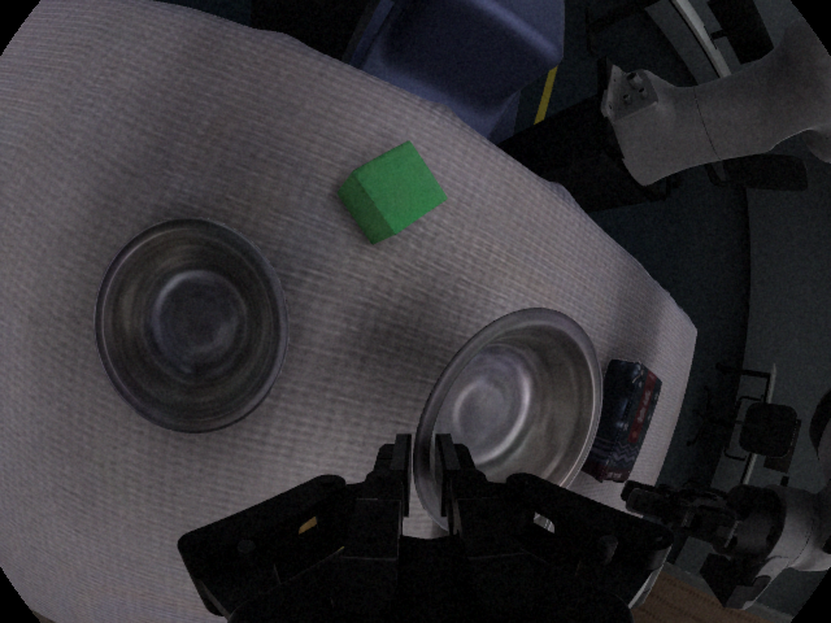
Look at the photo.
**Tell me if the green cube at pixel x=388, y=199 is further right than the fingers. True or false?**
False

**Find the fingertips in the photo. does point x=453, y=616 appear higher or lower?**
Lower

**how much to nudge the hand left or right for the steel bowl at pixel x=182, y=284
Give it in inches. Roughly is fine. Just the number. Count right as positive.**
-7

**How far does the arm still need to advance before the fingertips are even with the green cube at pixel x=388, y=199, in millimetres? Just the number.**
75

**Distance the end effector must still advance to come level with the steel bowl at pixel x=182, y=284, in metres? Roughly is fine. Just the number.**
0.06

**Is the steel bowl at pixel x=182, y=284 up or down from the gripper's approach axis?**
up

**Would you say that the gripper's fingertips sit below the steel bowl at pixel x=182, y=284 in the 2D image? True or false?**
True

